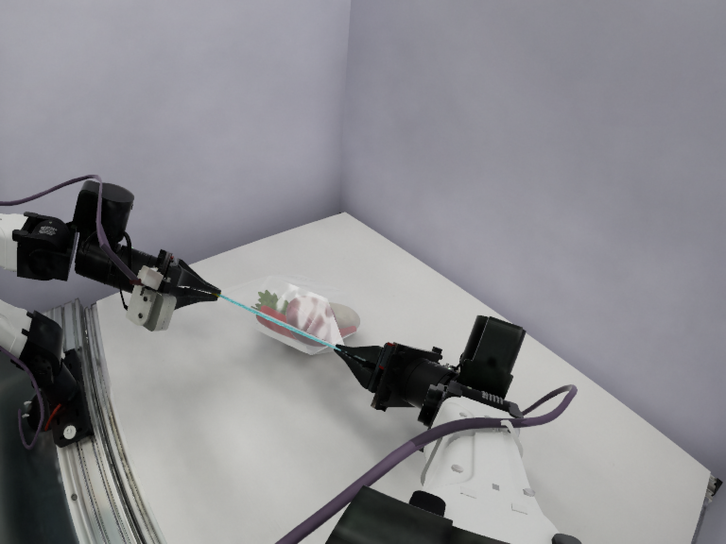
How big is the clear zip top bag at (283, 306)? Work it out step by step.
Physical span: about 20.3 cm
Opposite edges: (231, 287), (354, 332)
Apparent span = sqrt((354 - 231)^2 + (332 - 287)^2) = 131 px
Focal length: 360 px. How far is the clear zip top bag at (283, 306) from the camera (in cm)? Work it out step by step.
Distance from the camera = focal length * physical span / apparent span = 360 * 20.3 / 131 = 55.8 cm
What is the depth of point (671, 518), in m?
0.317
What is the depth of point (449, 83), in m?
0.617
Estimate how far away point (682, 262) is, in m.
0.389
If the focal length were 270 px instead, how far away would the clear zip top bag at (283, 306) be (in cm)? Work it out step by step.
Distance from the camera = focal length * physical span / apparent span = 270 * 20.3 / 131 = 41.8 cm
